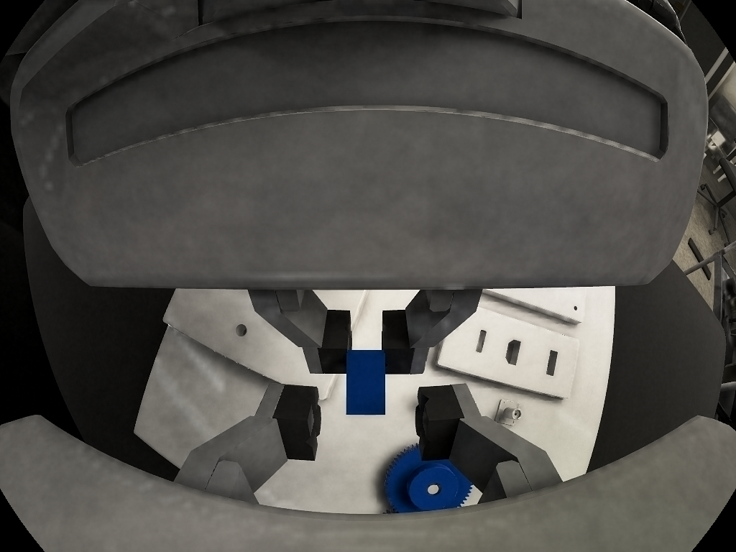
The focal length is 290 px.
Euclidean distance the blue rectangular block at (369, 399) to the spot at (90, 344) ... 32.5 centimeters
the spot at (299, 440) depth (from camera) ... 6.9 centimeters
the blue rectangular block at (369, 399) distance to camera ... 8.5 centimeters
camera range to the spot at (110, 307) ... 22.3 centimeters
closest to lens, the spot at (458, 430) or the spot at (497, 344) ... the spot at (458, 430)
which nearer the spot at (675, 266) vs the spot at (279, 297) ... the spot at (279, 297)
